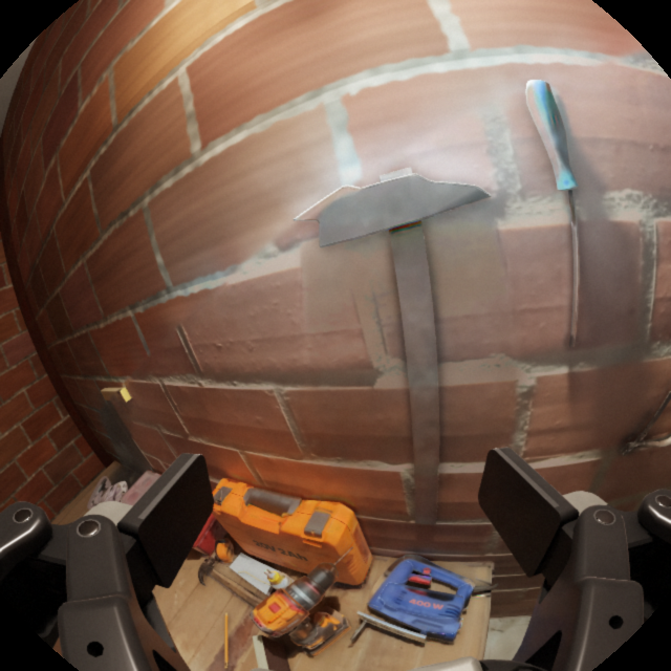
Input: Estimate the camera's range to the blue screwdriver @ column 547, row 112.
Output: approx. 5.1 in
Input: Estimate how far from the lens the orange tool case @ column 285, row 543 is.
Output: approx. 17.7 in
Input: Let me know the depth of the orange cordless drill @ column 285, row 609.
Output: approx. 11.4 in
